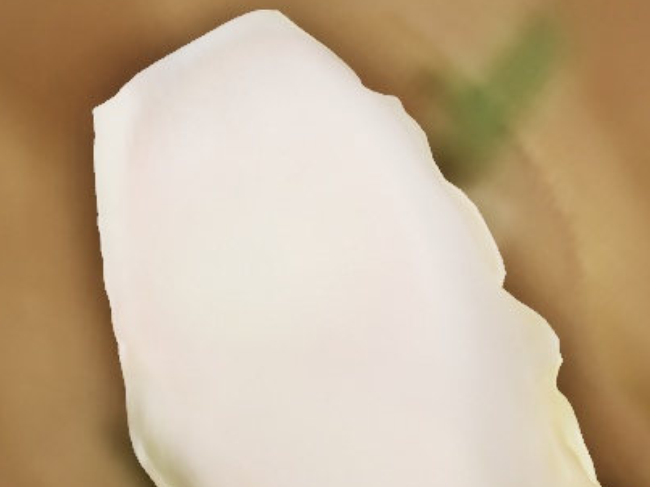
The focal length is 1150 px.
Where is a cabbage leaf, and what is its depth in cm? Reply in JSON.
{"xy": [323, 249], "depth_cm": 12.1}
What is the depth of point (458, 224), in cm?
12.8
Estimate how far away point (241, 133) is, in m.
0.127
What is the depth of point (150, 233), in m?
0.129
